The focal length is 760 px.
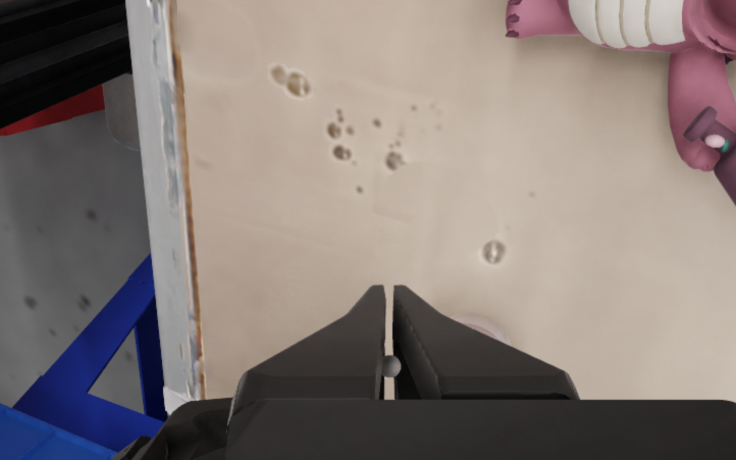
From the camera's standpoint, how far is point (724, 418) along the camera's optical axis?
0.098m

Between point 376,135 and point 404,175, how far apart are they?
16mm

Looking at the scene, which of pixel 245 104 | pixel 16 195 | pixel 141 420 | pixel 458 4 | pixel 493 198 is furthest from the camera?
pixel 16 195

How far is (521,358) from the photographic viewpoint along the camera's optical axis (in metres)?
0.115

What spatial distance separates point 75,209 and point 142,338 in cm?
36.9

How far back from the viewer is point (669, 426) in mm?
98

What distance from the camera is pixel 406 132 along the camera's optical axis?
247 millimetres

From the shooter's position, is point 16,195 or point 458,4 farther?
point 16,195

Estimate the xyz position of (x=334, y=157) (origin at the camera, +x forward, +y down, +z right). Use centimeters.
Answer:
(26.2, -2.5, -1.1)

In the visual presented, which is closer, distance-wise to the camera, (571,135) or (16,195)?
(571,135)

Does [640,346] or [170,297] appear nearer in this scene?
[640,346]

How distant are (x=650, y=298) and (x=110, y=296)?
1413 mm

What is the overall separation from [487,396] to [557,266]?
152 millimetres

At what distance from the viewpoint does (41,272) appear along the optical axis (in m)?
1.565

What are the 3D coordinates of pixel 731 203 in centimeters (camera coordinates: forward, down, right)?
(21.7, -0.8, 10.3)

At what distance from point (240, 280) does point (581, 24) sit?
6.88 inches

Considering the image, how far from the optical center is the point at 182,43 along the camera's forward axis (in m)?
0.264

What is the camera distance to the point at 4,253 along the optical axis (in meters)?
1.583

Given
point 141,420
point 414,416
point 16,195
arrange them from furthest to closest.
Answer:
point 16,195 → point 141,420 → point 414,416

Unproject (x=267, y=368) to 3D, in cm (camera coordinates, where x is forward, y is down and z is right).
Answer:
(10.9, 2.0, -1.4)

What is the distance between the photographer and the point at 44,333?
5.431 ft

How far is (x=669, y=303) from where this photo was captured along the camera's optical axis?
0.783ft

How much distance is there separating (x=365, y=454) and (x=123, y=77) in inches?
38.33
